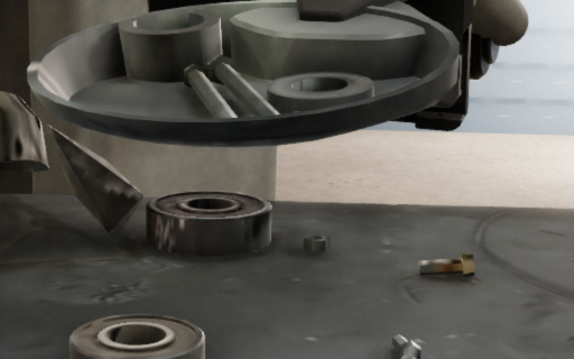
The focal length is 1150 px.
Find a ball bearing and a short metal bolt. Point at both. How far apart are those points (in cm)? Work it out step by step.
Ball bearing: at (201, 235), depth ≈ 40.8 cm
Short metal bolt: at (456, 264), depth ≈ 39.1 cm
Difference in the image plane ≈ 8.9 cm
Depth difference = 40.8 - 39.1 = 1.7 cm
Total distance = sqrt(difference in the image plane^2 + depth difference^2) = sqrt(8.9^2 + 1.7^2) = 9.1 cm
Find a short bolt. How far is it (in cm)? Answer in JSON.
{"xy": [404, 349], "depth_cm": 30.8}
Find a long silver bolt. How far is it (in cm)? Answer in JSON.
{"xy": [216, 109], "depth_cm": 32.1}
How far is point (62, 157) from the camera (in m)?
0.41
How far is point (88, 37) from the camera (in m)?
0.37
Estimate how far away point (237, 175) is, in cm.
82.4
